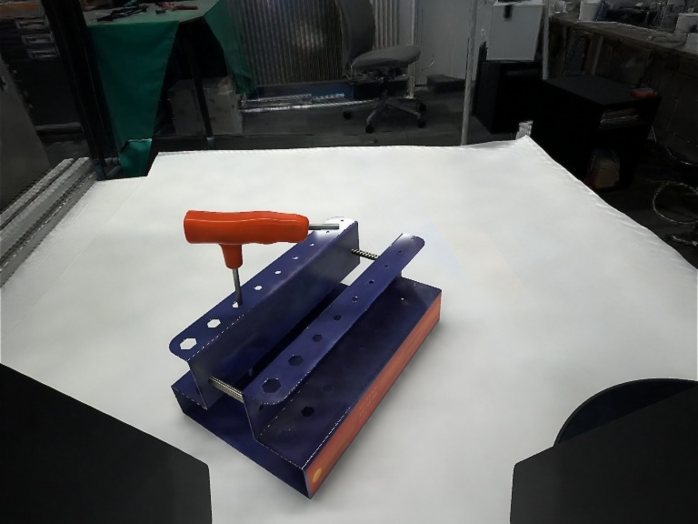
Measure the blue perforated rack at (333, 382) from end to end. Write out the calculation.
Physical size ≈ 19.4 cm
Endpoints: (225, 442), (361, 251)
Size in pixels = √((361 − 225)² + (442 − 251)²) = 234 px
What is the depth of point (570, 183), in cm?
57.4
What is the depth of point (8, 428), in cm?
3.1
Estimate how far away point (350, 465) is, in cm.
29.5
